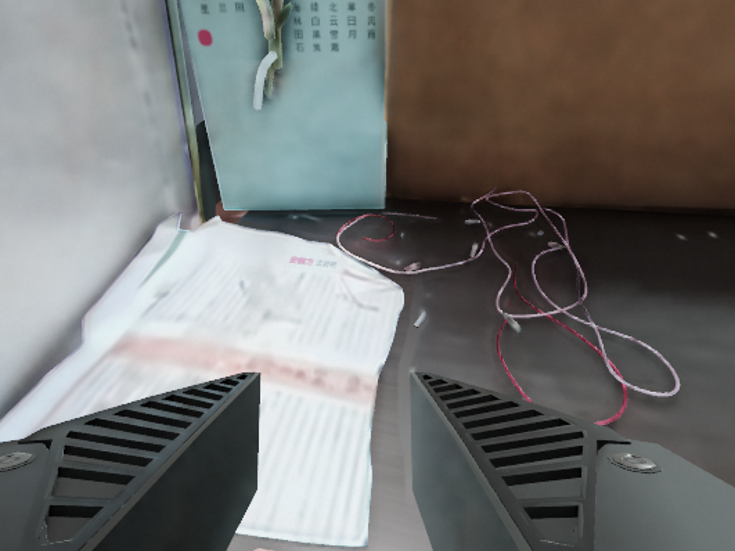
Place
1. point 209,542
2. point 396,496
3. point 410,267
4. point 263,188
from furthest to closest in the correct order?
point 263,188
point 410,267
point 396,496
point 209,542

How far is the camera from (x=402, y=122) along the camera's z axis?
0.30 m

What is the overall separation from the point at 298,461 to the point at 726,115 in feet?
1.15

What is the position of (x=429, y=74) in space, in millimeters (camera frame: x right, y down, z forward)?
(42, -142, 263)

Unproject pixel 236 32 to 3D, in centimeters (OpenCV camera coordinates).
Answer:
(-9.2, -17.0, 25.3)

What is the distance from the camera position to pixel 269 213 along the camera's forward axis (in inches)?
13.33

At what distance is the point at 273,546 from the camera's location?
14.4cm

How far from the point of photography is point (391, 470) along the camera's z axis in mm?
166

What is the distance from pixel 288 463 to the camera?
0.16 m

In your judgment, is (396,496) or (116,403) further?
(116,403)

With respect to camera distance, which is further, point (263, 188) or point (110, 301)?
point (263, 188)

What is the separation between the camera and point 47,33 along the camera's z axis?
0.16 m

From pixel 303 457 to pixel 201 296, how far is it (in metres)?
0.12

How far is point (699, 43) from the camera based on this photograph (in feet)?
0.78

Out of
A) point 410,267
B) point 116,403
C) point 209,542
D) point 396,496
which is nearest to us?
point 209,542

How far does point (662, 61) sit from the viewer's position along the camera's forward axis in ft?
0.81

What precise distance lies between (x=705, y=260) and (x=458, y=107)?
20.6cm

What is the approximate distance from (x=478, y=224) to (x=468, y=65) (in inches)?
4.94

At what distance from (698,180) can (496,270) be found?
7.78 inches

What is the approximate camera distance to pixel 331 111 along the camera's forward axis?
0.29 metres

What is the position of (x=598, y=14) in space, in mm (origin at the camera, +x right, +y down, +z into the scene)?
(137, -157, 225)

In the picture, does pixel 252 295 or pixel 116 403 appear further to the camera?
pixel 252 295

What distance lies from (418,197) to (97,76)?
25.7 cm
